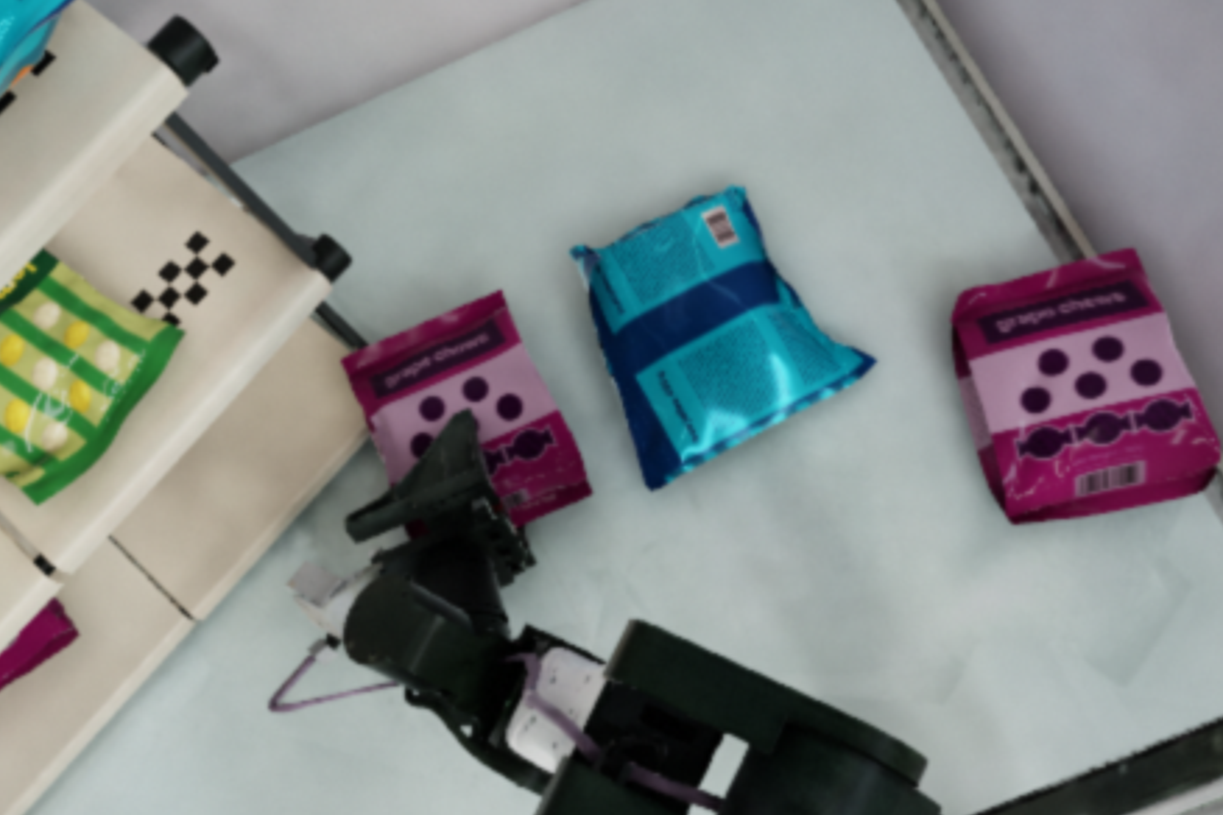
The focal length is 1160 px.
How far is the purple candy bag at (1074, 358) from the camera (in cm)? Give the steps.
Actual span ≈ 17.3 cm
Edges: (1051, 268), (1113, 510)
Span in pixels = sqrt((1113 - 1051)^2 + (510 - 268)^2) = 250 px
Depth = focal length * actual span / span in pixels = 1160 * 17.3 / 250 = 80.3 cm
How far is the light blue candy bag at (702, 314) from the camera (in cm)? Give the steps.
Actual span ≈ 17.7 cm
Edges: (651, 220), (764, 429)
Span in pixels = sqrt((764 - 651)^2 + (429 - 220)^2) = 238 px
Depth = focal length * actual span / span in pixels = 1160 * 17.7 / 238 = 86.3 cm
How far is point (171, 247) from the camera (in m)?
0.716
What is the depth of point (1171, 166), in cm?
75.3
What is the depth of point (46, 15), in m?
0.469
